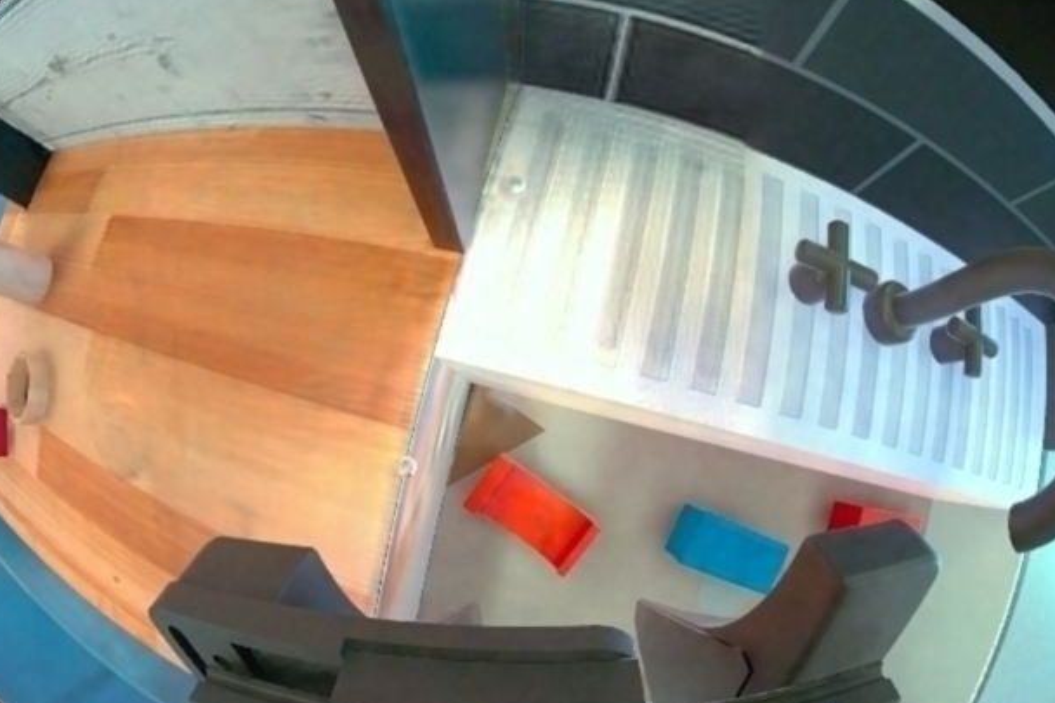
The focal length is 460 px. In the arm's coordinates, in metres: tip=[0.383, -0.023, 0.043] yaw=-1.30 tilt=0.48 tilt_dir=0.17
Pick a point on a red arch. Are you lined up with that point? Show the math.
Red arch: pixel (497, 488)
Spot straight below the gripper: (550, 561)
Gap right in the image ≈ -0.025 m
Gap up in the image ≈ 0.038 m
Image right, in the arm's axes = (cos(yaw), sin(yaw)) = (cos(-1.30), sin(-1.30)) = (0.267, -0.964)
Image up, in the arm's axes = (-sin(yaw), cos(yaw)) = (0.964, 0.267)
Move = gap right · image right + gap up · image up = -0.025 · (0.267, -0.964) + 0.038 · (0.964, 0.267) = (0.030, 0.034) m
Goal = tip + move = (0.383, -0.023) + (0.030, 0.034) = (0.413, 0.011) m
Distance to move = √(0.030² + 0.034²) = 0.045 m
Lined up (within 0.02 m)? 0.045 ≥ 0.02, so no
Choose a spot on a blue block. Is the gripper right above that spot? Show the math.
Blue block: pixel (731, 549)
Spot straight below the gripper: (550, 561)
Gap right in the image ≈ 0.092 m
Gap up in the image ≈ 0.002 m
Image right, in the arm's axes = (cos(yaw), sin(yaw)) = (cos(-1.30), sin(-1.30)) = (0.267, -0.964)
Image up, in the arm's axes = (-sin(yaw), cos(yaw)) = (0.964, 0.267)
Move = gap right · image right + gap up · image up = 0.092 · (0.267, -0.964) + 0.002 · (0.964, 0.267) = (0.026, -0.088) m
Goal = tip + move = (0.383, -0.023) + (0.026, -0.088) = (0.409, -0.111) m
Distance to move = √(0.026² + (-0.088)²) = 0.092 m
Lined up (within 0.02 m)? 0.092 ≥ 0.02, so no
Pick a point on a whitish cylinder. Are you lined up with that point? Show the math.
Whitish cylinder: pixel (33, 289)
Spot straight below the gripper: (550, 561)
Gap right in the image ≈ -0.283 m
Gap up in the image ≈ 0.144 m
Image right, in the arm's axes = (cos(yaw), sin(yaw)) = (cos(-1.30), sin(-1.30)) = (0.267, -0.964)
Image up, in the arm's axes = (-sin(yaw), cos(yaw)) = (0.964, 0.267)
Move = gap right · image right + gap up · image up = -0.283 · (0.267, -0.964) + 0.144 · (0.964, 0.267) = (0.063, 0.311) m
Goal = tip + move = (0.383, -0.023) + (0.063, 0.311) = (0.446, 0.288) m
Distance to move = √(0.063² + 0.311²) = 0.317 m
Lined up (within 0.02 m)? 0.317 ≥ 0.02, so no
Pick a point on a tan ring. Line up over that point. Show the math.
Tan ring: pixel (25, 365)
Spot straight below the gripper: (550, 561)
Gap right in the image ≈ -0.294 m
Gap up in the image ≈ 0.102 m
Image right, in the arm's axes = (cos(yaw), sin(yaw)) = (cos(-1.30), sin(-1.30)) = (0.267, -0.964)
Image up, in the arm's axes = (-sin(yaw), cos(yaw)) = (0.964, 0.267)
Move = gap right · image right + gap up · image up = -0.294 · (0.267, -0.964) + 0.102 · (0.964, 0.267) = (0.020, 0.311) m
Goal = tip + move = (0.383, -0.023) + (0.020, 0.311) = (0.403, 0.288) m
Distance to move = √(0.020² + 0.311²) = 0.312 m
Already lined up (within 0.02 m)? 0.312 ≥ 0.02, so no
